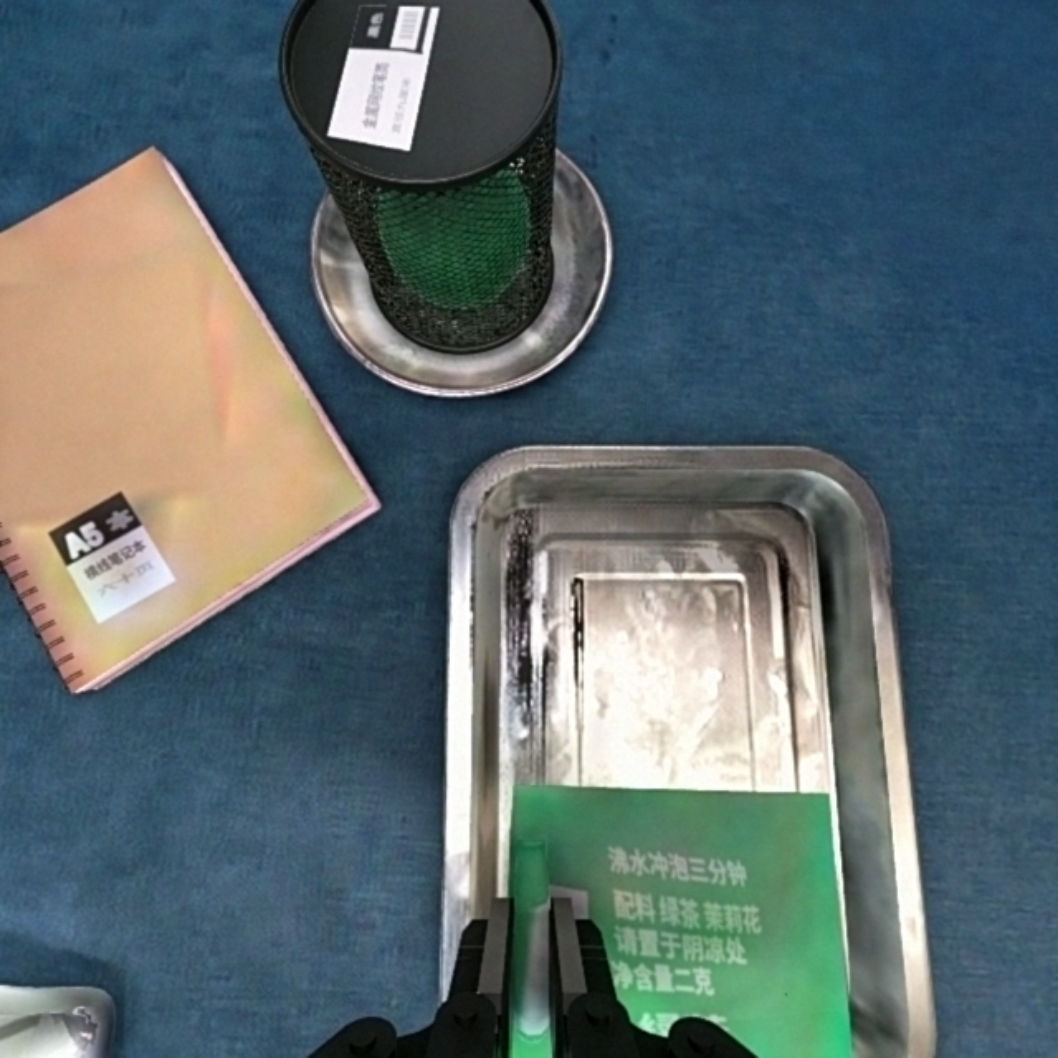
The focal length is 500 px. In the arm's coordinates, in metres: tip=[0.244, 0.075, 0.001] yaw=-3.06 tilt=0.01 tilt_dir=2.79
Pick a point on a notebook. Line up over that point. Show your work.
Notebook: at (109, 329)
Going straight down, the gripper lands at: (529, 820)
Offset right in the image ≈ -0.186 m
Offset up in the image ≈ 0.212 m
Image right, in the arm's axes = (cos(yaw), sin(yaw)) = (cos(-3.06), sin(-3.06)) = (-0.997, -0.082)
Image up, in the arm's axes = (-sin(yaw), cos(yaw)) = (0.082, -0.997)
Move = offset right × image right + offset up × image up = -0.186 × (-0.997, -0.082) + 0.212 × (0.082, -0.997) = (0.203, -0.196) m
Goal = tip + move = (0.244, 0.075) + (0.203, -0.196) = (0.447, -0.121) m
Distance to move = √(0.203² + (-0.196)²) = 0.282 m
Lined up already (within 0.02 m)? 0.282 ≥ 0.02, so no
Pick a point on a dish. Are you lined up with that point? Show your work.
Dish: at (579, 298)
Going straight down, the gripper lands at: (529, 820)
Offset right in the image ≈ 0.025 m
Offset up in the image ≈ 0.232 m
Image right, in the arm's axes = (cos(yaw), sin(yaw)) = (cos(-3.06), sin(-3.06)) = (-0.997, -0.082)
Image up, in the arm's axes = (-sin(yaw), cos(yaw)) = (0.082, -0.997)
Move = offset right × image right + offset up × image up = 0.025 × (-0.997, -0.082) + 0.232 × (0.082, -0.997) = (-0.006, -0.233) m
Goal = tip + move = (0.244, 0.075) + (-0.006, -0.233) = (0.238, -0.158) m
Distance to move = √((-0.006)² + (-0.233)²) = 0.233 m
Lined up (within 0.02 m)? 0.233 ≥ 0.02, so no
